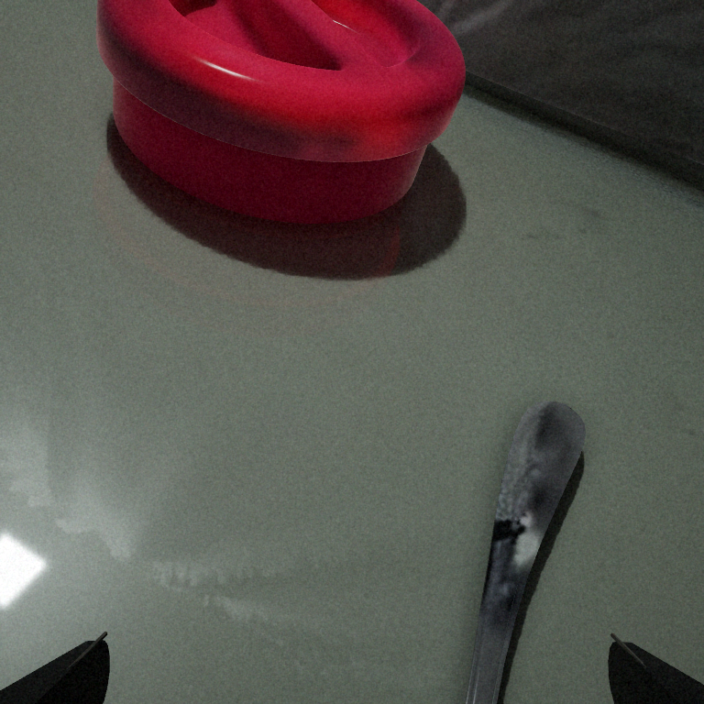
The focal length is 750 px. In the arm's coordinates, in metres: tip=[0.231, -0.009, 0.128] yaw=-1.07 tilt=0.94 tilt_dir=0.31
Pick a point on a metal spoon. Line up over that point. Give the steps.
Metal spoon: pixel (544, 438)
Spot straight below the gripper: below the image
Error right in the image: about 0.077 m
Error up in the image: about 0.099 m
Image right, in the arm's axes = (cos(yaw), sin(yaw)) = (cos(-1.07), sin(-1.07)) = (0.480, -0.877)
Image up, in the arm's axes = (-sin(yaw), cos(yaw)) = (0.877, 0.480)
Move = error right * image right + error up * image up = 0.077 * (0.480, -0.877) + 0.099 * (0.877, 0.480) = (0.124, -0.020) m
New position = tip + move = (0.231, -0.009) + (0.124, -0.020) = (0.355, -0.029) m
Length of the move = sqrt(0.124^2 + (-0.020)^2) = 0.126 m
Lined up already (within 0.02 m)? 0.126 >= 0.02, so no
